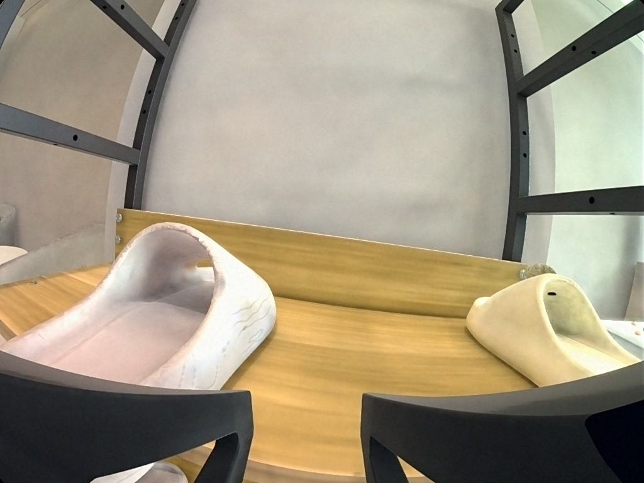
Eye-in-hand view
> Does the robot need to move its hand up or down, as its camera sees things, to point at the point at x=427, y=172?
Up.
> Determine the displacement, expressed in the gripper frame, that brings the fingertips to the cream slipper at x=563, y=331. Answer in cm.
Right by 24.1 cm, down by 2.5 cm and forward by 12.5 cm.
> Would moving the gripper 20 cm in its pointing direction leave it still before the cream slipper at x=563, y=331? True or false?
False.
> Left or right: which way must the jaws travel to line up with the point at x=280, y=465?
Left.
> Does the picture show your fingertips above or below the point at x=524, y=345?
Below.
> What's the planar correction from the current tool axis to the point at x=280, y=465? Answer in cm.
Left by 1.2 cm and down by 3.6 cm.
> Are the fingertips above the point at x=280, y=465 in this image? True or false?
True.
